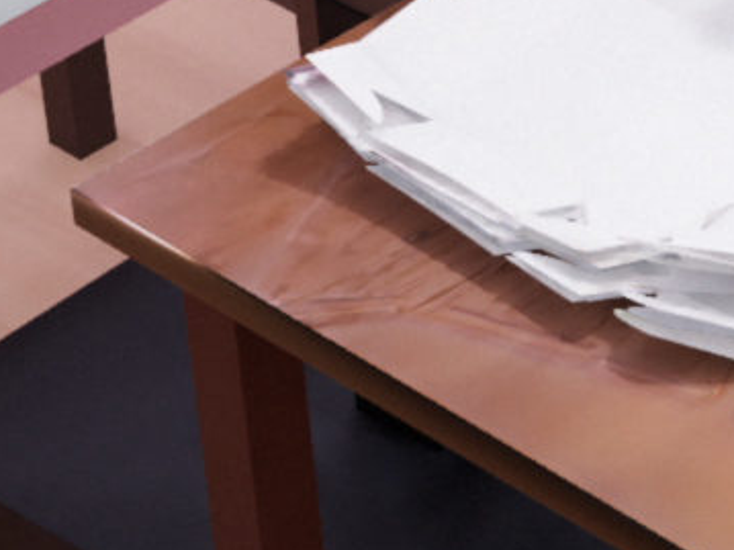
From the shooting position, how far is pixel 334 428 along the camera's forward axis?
3.658 metres

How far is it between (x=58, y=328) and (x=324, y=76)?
80.6 centimetres

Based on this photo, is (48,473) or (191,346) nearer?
(191,346)

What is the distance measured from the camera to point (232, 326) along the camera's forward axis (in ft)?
9.987

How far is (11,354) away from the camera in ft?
12.332

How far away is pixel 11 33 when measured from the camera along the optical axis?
378.0 centimetres

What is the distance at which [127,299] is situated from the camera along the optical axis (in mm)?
3802

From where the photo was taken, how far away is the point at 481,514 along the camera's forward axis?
356.7 centimetres

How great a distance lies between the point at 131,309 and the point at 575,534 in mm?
428

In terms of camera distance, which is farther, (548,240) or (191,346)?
(191,346)

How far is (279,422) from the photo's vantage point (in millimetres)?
3104

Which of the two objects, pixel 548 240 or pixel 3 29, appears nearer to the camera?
pixel 548 240

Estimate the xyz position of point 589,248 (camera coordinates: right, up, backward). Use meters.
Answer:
(0.123, 0.015, -2.875)

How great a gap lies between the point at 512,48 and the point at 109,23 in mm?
831

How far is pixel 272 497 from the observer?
10.261ft

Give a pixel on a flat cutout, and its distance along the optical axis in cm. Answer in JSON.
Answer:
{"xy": [542, 43], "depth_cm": 307.1}

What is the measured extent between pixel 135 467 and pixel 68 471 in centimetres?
4.7

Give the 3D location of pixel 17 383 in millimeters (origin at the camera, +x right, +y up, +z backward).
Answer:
(-249, -77, -3730)
